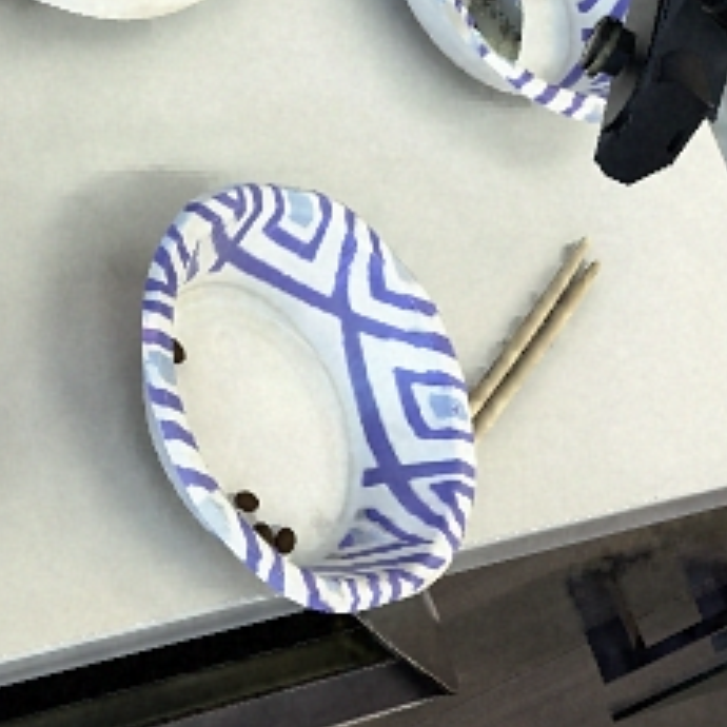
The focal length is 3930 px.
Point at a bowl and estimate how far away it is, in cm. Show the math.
Position in the image: (339, 374)
Opposite edges: (251, 183), (357, 609)
Size in pixels = sqrt((357 - 251)^2 + (609 - 183)^2) = 439 px
Physical size ≈ 14.8 cm
Depth = focal length * physical size / size in pixels = 3930 * 14.8 / 439 = 132.5 cm
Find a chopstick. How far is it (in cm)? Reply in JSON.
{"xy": [510, 358], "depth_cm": 144.3}
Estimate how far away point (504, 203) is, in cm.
149.4
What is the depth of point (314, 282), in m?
1.354
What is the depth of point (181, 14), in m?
1.403
